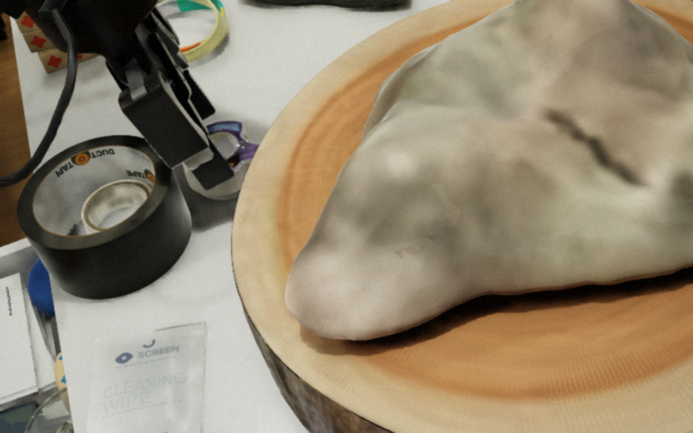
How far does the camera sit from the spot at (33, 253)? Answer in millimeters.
1038 mm
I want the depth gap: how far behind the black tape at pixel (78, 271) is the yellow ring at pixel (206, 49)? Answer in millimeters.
156 mm
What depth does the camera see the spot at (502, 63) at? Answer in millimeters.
588 mm
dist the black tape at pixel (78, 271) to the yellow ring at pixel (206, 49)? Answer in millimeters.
228 mm
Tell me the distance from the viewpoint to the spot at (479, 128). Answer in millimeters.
558 mm
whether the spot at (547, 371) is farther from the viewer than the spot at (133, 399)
No
